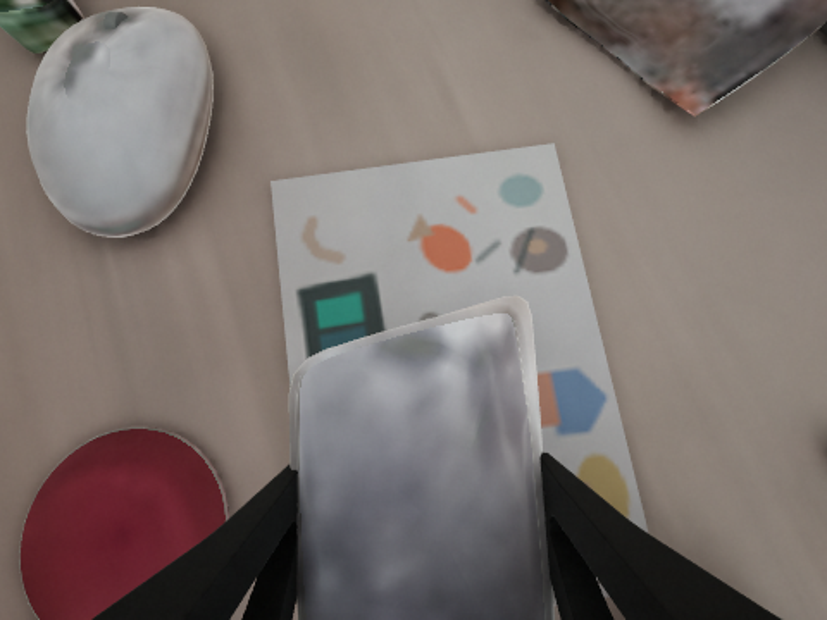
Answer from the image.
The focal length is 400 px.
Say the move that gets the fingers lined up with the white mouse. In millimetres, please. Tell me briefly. Needs 133 millimeters left and 83 millimeters up to point at the white mouse.
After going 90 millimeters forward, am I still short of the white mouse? yes
